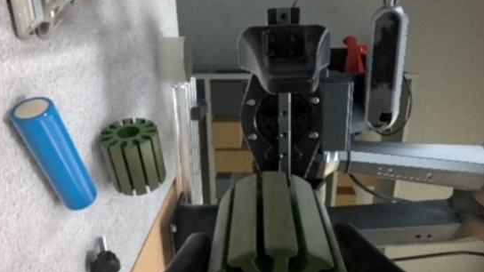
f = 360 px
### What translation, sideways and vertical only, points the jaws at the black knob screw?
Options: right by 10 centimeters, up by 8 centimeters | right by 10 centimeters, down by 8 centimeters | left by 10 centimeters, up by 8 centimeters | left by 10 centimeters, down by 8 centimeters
left by 10 centimeters, down by 8 centimeters

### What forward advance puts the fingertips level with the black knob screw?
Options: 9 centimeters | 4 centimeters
9 centimeters

